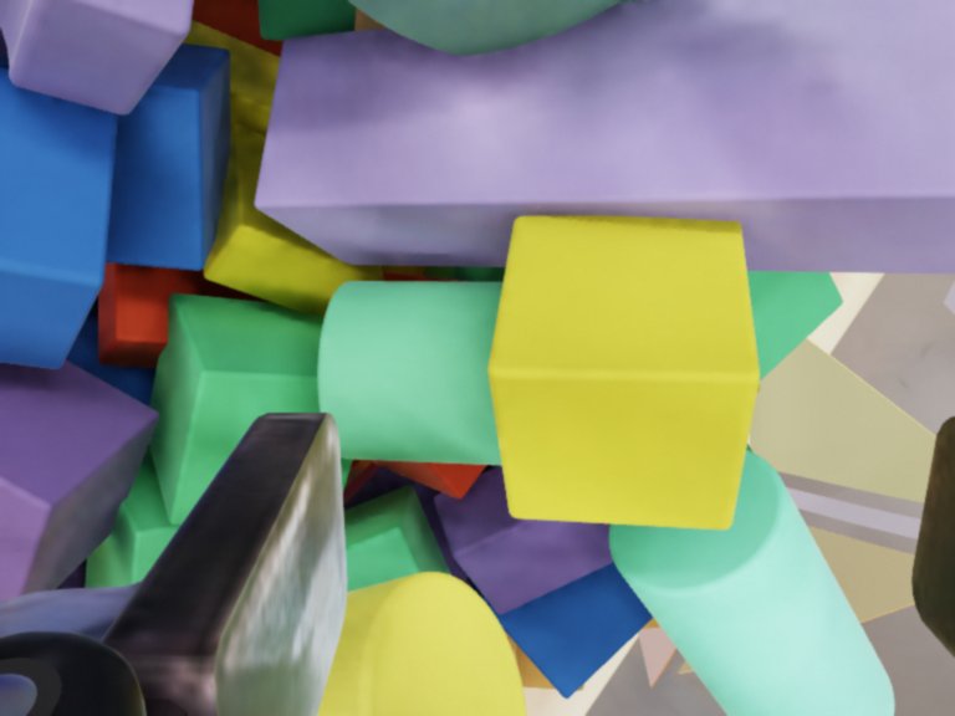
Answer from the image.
[INFO] vertical error from the gripper axis to the spot at pixel 479,312, wrist view: up 0.1 cm
[INFO] the yellow cube depth (from camera): 11.5 cm
[INFO] the spot at pixel 282,368 along-axis distance ahead of gripper: 7.8 cm
[INFO] the spot at pixel 282,368 sideways distance from gripper: left 5.3 cm
